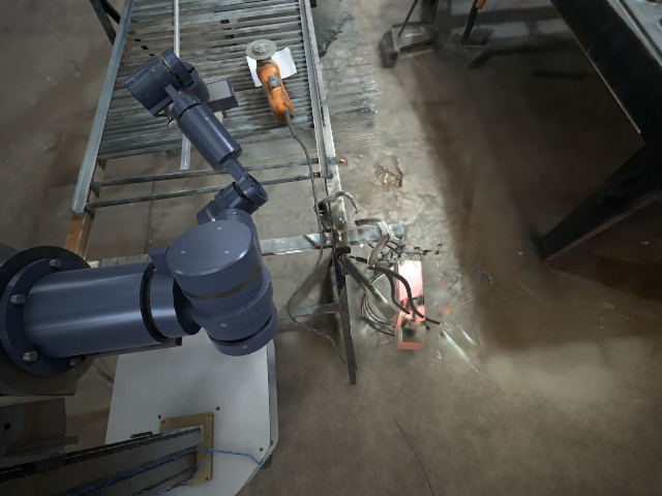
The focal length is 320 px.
distance between the orange angle grinder at <264, 59> and pixel <417, 62> (inches) = 70.8
distance from camera to the grey steel rail at <88, 162> (inches) = 35.6
range offset the frame bar at <343, 246> behind pixel <39, 362> (inches) = 16.6
camera depth of the orange angle grinder at <264, 59> (inches) = 38.1
